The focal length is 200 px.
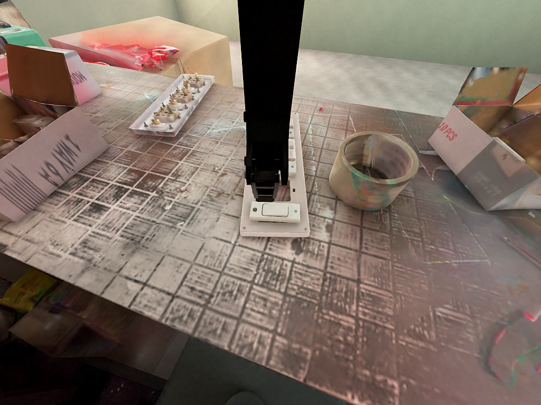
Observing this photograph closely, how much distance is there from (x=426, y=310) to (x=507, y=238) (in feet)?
0.490

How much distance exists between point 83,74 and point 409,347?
26.20 inches

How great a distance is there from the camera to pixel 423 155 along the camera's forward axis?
32.0 centimetres

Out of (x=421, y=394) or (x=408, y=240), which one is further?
(x=408, y=240)

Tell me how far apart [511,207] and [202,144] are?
43.8 centimetres

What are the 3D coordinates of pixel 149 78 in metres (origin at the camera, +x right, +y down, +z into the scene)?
(-0.298, -0.305, 0.492)

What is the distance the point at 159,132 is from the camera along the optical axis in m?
0.327

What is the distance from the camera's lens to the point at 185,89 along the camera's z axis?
39.4 cm

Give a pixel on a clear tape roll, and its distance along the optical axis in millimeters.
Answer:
(373, 195), 229 millimeters

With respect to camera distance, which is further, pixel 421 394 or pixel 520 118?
pixel 520 118

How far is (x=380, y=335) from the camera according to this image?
173 mm

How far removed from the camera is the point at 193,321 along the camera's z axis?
0.178 metres

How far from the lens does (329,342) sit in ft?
0.556

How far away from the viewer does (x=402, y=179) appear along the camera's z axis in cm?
21.4

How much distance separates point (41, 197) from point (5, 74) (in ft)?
0.767

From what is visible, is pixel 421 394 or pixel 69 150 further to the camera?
pixel 69 150

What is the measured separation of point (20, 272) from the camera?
2.510ft

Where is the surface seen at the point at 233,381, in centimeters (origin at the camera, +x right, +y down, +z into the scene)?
(-10.3, 49.4, 55.2)
